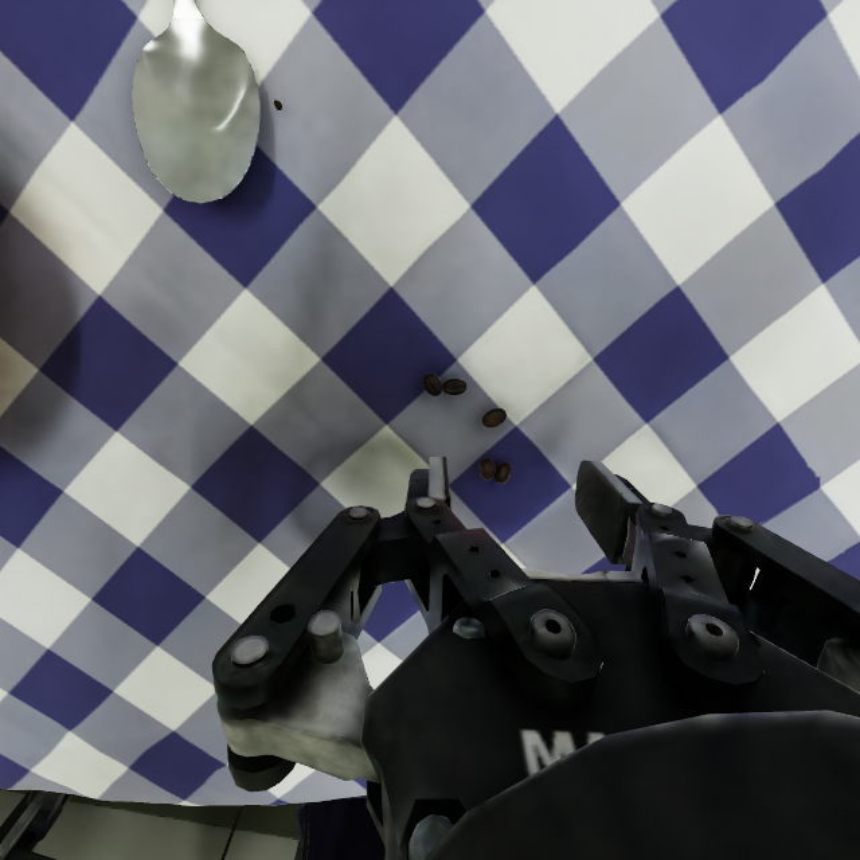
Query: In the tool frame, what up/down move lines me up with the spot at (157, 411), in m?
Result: up: 0.020 m
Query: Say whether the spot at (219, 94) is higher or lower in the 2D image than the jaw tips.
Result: higher
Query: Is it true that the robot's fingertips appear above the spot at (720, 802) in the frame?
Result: yep
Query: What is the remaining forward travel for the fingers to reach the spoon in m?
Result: approximately 0.019 m
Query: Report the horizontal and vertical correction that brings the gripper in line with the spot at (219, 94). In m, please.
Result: left: 0.104 m, up: 0.135 m
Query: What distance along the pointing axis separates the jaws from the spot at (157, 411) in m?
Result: approximately 0.025 m
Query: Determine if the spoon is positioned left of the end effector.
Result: yep
